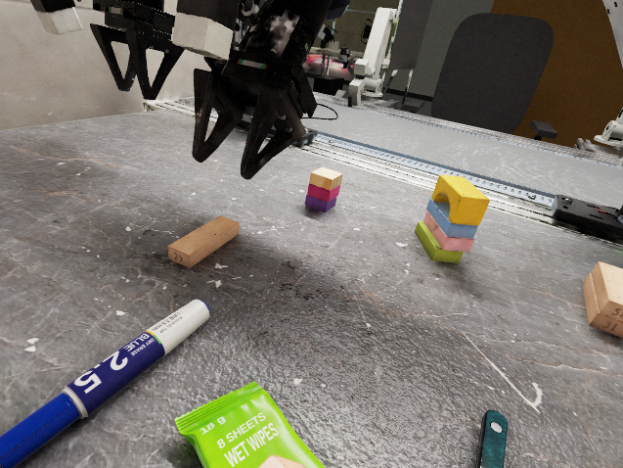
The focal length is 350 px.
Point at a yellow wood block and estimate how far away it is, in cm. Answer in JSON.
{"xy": [462, 191], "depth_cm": 33.7}
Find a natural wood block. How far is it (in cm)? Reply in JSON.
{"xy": [219, 234], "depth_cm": 33.6}
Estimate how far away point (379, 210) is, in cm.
45.6
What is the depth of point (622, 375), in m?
0.26
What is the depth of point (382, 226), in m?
0.42
